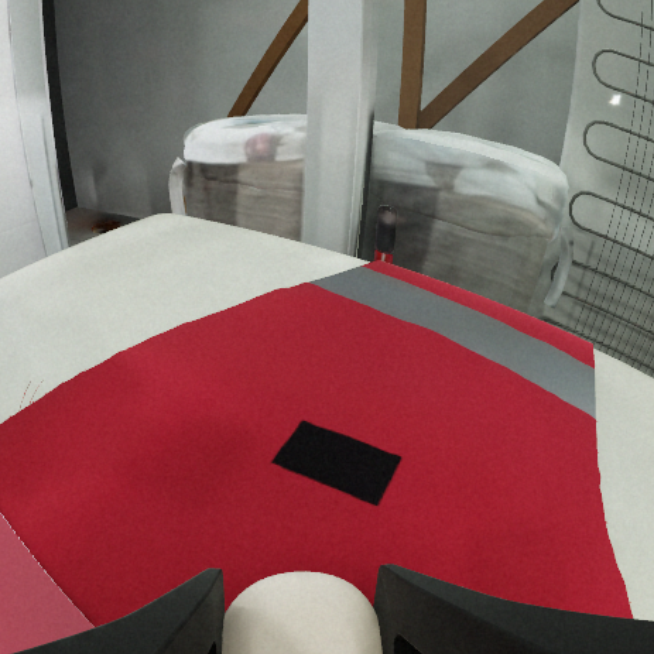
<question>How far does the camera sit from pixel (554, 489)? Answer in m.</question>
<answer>0.141 meters</answer>
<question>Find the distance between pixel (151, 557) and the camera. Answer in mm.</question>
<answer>104 millimeters</answer>
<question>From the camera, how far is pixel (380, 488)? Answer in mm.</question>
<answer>137 millimeters</answer>
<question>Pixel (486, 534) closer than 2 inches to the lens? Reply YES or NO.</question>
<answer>NO</answer>
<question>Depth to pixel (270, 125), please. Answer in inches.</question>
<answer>21.6 inches</answer>
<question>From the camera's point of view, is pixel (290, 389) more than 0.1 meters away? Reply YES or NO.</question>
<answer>YES</answer>
